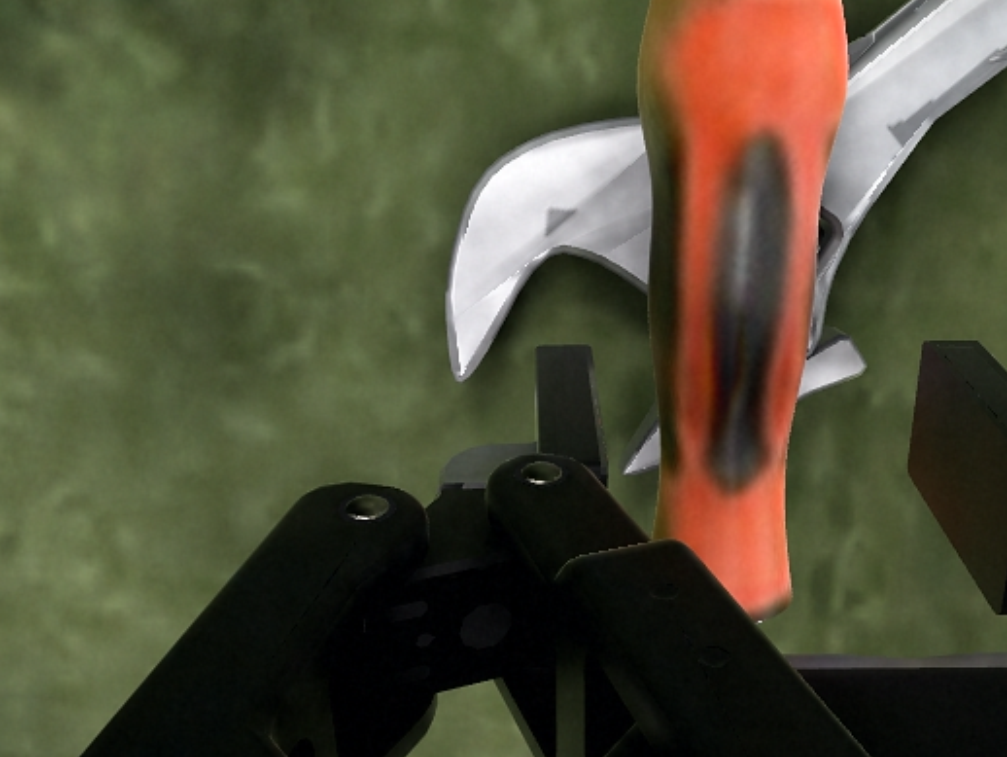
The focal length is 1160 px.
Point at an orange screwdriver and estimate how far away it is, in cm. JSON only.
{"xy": [718, 67], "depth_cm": 16.5}
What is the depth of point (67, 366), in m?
0.218
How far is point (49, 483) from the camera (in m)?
0.222
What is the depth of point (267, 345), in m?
0.218
